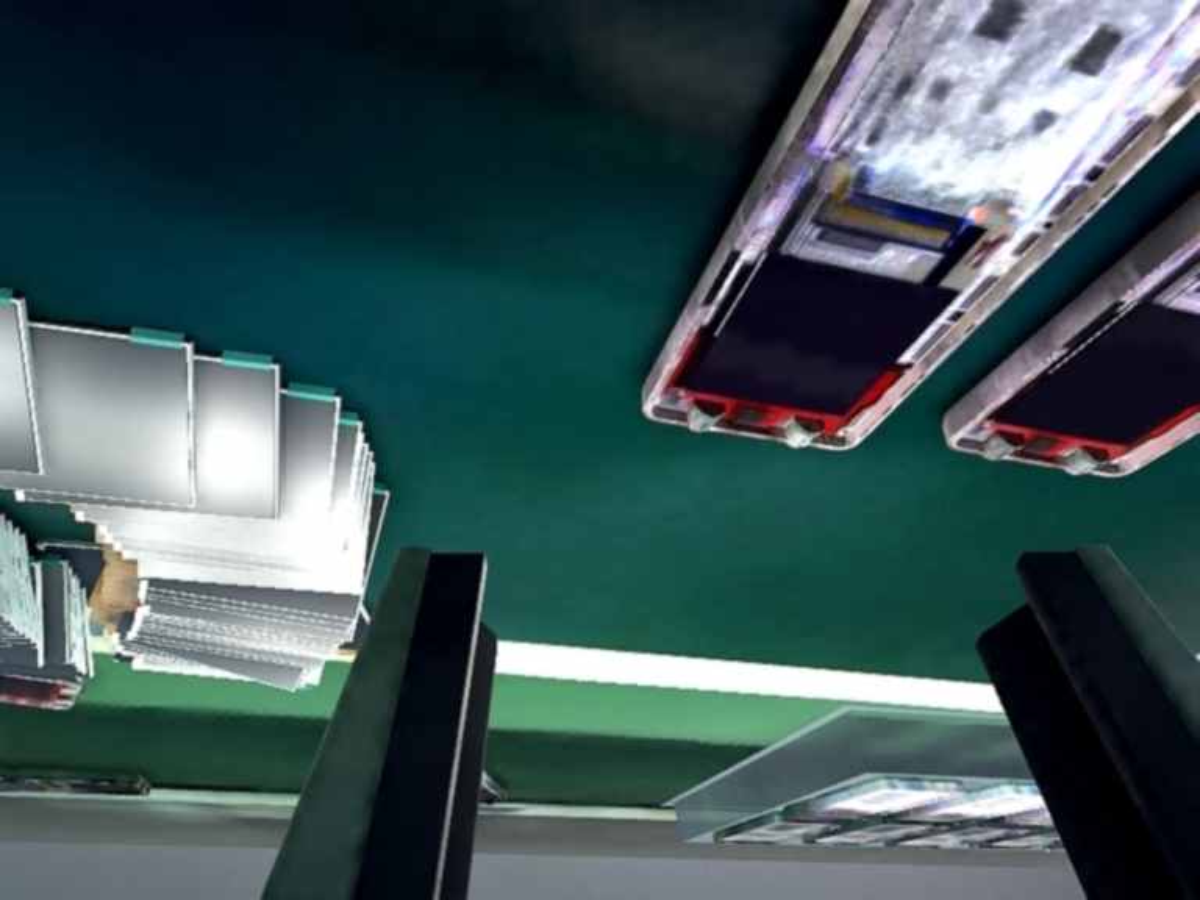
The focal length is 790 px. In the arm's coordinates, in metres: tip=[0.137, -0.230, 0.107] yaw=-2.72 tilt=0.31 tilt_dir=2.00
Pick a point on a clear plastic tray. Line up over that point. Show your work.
Clear plastic tray: pixel (902, 742)
Where the gripper would land: (703, 255)
Gap right in the picture ≈ 0.157 m
Gap up in the picture ≈ -0.372 m
Picture right, in the arm's axes = (cos(yaw), sin(yaw)) = (cos(-2.72), sin(-2.72)) = (-0.912, -0.409)
Picture up, in the arm's axes = (-sin(yaw), cos(yaw)) = (0.409, -0.912)
Move = gap right × picture right + gap up × picture up = 0.157 × (-0.912, -0.409) + (-0.372) × (0.409, -0.912) = (-0.295, 0.275) m
Goal = tip + move = (0.137, -0.230) + (-0.295, 0.275) = (-0.158, 0.045) m
Length of the move = √((-0.295)² + 0.275²) = 0.403 m
Lined up to begin with (within 0.02 m)? 0.403 ≥ 0.02, so no
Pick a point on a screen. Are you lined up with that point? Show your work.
Screen: pixel (132, 442)
Where the gripper would land: (703, 255)
Gap right in the picture ≈ -0.132 m
Gap up in the picture ≈ -0.042 m
Picture right, in the arm's axes = (cos(yaw), sin(yaw)) = (cos(-2.72), sin(-2.72)) = (-0.912, -0.409)
Picture up, in the arm's axes = (-sin(yaw), cos(yaw)) = (0.409, -0.912)
Move = gap right × picture right + gap up × picture up = -0.132 × (-0.912, -0.409) + (-0.042) × (0.409, -0.912) = (0.103, 0.092) m
Goal = tip + move = (0.137, -0.230) + (0.103, 0.092) = (0.240, -0.138) m
Length of the move = √(0.103² + 0.092²) = 0.138 m
Lined up (within 0.02 m)? 0.138 ≥ 0.02, so no
